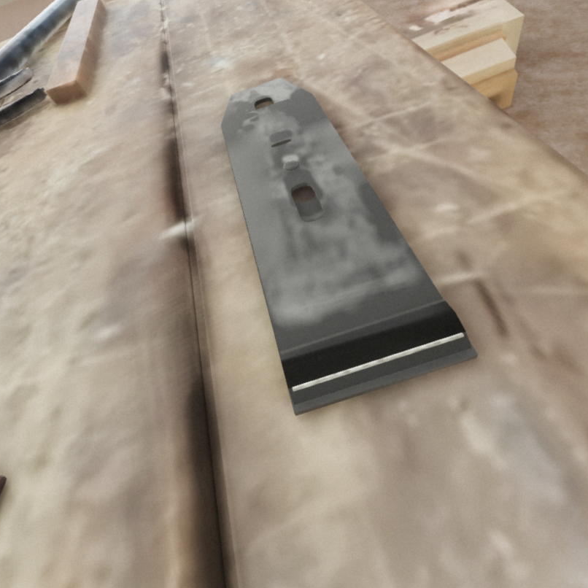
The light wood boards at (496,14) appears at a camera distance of one hundred fifty centimetres.
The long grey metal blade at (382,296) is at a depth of twelve centimetres.
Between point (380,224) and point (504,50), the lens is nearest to point (380,224).
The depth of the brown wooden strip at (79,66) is twenty-six centimetres.
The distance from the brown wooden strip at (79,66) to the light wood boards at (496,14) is one hundred eighty-three centimetres.
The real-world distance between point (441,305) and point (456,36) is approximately one hundred seventy-nine centimetres.
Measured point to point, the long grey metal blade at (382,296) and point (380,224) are three centimetres apart.
